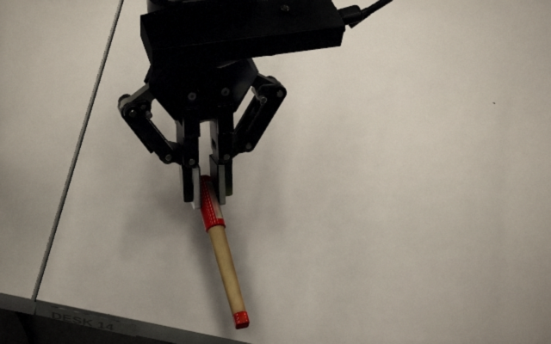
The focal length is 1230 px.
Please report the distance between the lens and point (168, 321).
I'd say 36.9 inches.
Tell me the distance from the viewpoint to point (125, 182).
Roughly 39.3 inches from the viewpoint.
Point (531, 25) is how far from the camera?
Depth: 45.8 inches.
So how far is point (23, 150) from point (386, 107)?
It comes to 12.5 inches.
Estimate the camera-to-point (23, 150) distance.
Its depth is about 39.3 inches.
